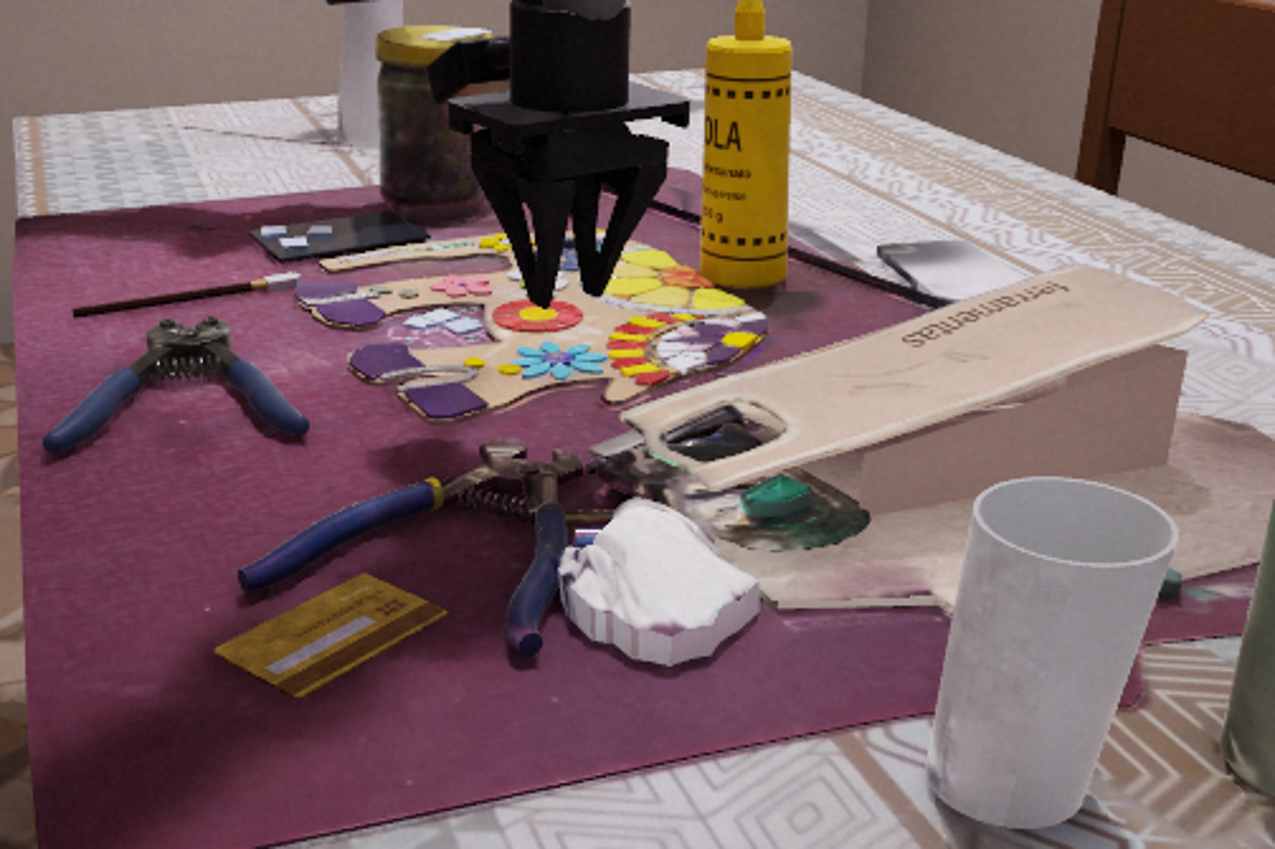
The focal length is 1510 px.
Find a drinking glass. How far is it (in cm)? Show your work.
Pixel: (1070, 624)
Endpoints: (976, 820), (1089, 481)
Span in pixels = sqrt((1089 - 976)^2 + (820 - 481)^2) = 357 px
True span ≈ 12.5 cm
Distance from the camera = focal length * true span / span in pixels = 1510 * 12.5 / 357 = 52.9 cm
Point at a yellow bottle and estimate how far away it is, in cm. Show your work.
Pixel: (733, 160)
Endpoints: (743, 288), (748, 40)
Span in pixels = sqrt((748 - 743)^2 + (288 - 40)^2) = 248 px
True span ≈ 16.7 cm
Distance from the camera = focal length * true span / span in pixels = 1510 * 16.7 / 248 = 101.7 cm
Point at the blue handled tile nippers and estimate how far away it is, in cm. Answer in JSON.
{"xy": [191, 340], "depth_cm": 93.1}
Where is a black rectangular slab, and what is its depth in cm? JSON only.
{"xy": [391, 229], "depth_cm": 117.4}
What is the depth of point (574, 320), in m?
0.981
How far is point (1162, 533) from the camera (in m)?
0.506
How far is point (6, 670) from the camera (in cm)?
207.9
